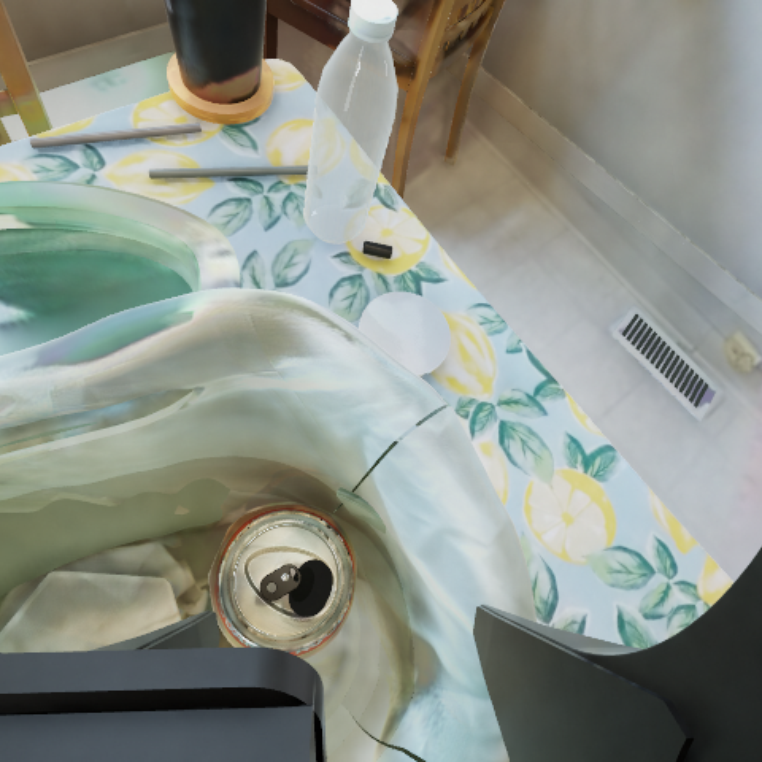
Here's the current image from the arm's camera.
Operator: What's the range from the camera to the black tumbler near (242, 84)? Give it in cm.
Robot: About 47.7 cm.
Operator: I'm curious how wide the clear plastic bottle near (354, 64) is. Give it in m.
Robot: About 0.054 m, judging by the image.
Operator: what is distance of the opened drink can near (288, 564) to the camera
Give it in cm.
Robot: 21.4 cm from the camera.
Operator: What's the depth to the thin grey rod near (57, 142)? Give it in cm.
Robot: 44.8 cm from the camera.
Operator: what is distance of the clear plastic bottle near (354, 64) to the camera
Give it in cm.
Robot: The clear plastic bottle near (354, 64) sits about 31.8 cm away.
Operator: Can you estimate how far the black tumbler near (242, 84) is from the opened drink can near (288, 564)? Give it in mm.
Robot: Estimated: 441 mm.
